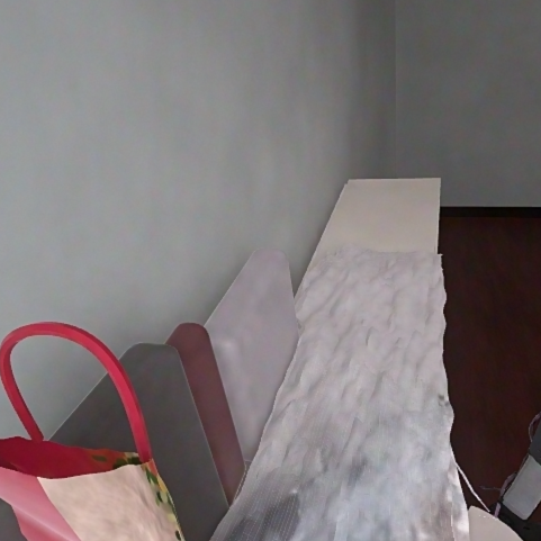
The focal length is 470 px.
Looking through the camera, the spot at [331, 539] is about 53.7 centimetres away.
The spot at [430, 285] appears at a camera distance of 96.6 centimetres.
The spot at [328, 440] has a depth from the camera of 63.9 centimetres.
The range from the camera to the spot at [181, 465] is 48.6 centimetres.
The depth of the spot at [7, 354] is 23.2 centimetres.
